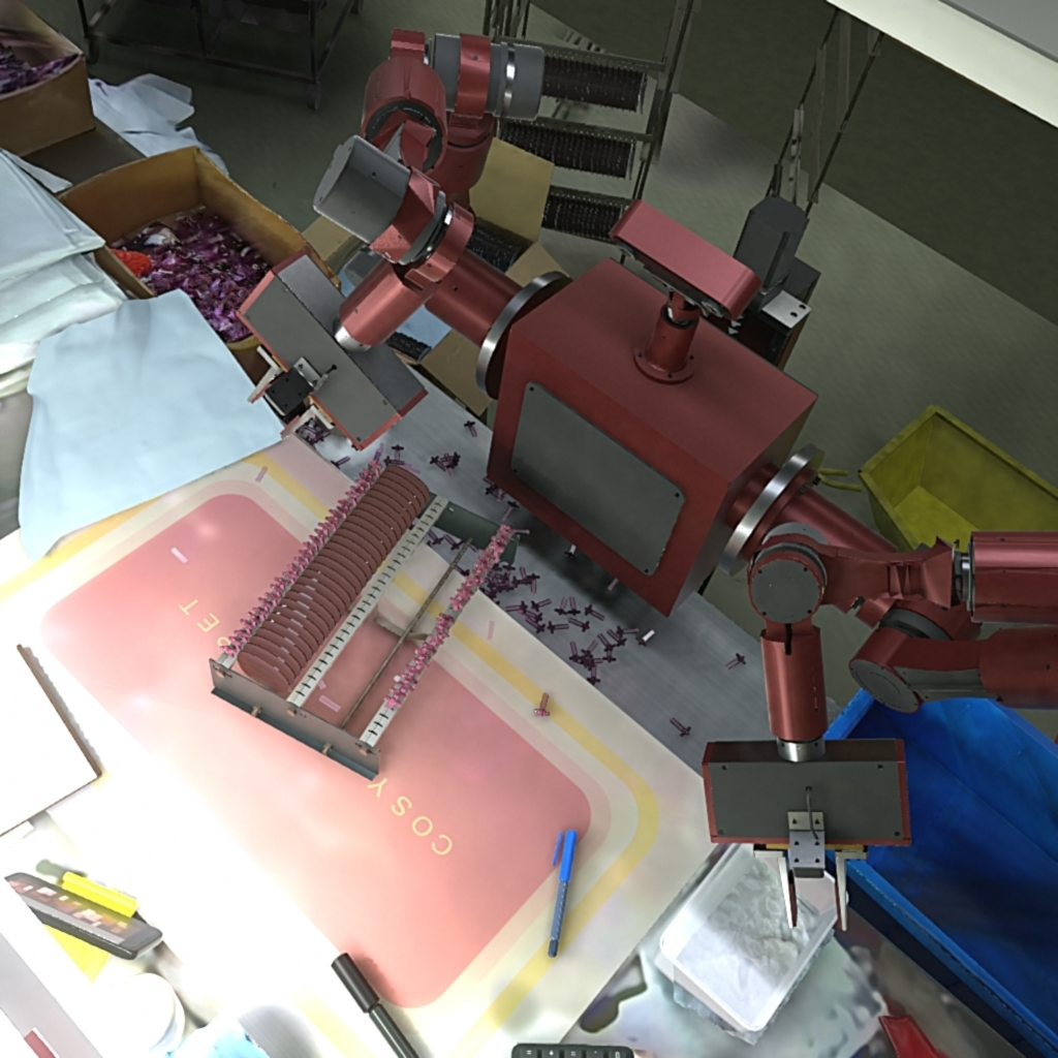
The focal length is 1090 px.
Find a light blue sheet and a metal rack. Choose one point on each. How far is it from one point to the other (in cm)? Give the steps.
Light blue sheet: pixel (118, 396), depth ≈ 133.7 cm
Metal rack: pixel (246, 691), depth ≈ 110.9 cm
Offset in the image plane ≈ 39.5 cm
Depth offset = 133.7 − 110.9 = 22.8 cm
Distance = √(offset in the image plane² + depth offset²) = √(39.5² + 22.8²) = 45.6 cm
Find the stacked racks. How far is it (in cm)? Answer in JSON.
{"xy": [624, 89], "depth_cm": 203.6}
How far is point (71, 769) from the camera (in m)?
1.06
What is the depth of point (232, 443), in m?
1.33
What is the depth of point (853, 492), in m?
2.67
